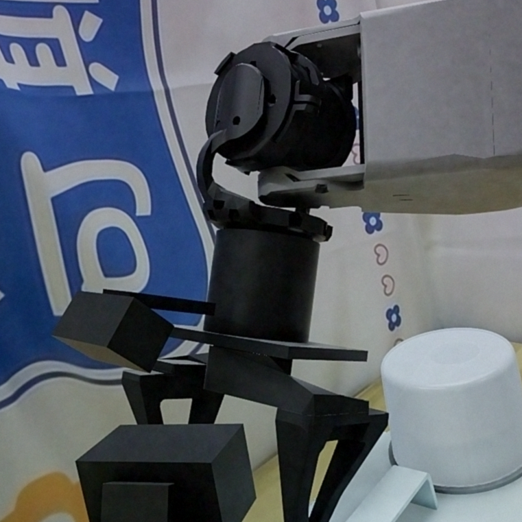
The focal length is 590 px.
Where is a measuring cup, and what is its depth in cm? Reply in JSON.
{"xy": [481, 416], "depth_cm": 29.6}
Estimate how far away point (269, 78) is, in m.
0.30
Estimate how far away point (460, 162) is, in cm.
27.5
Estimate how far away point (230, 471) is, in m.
0.16
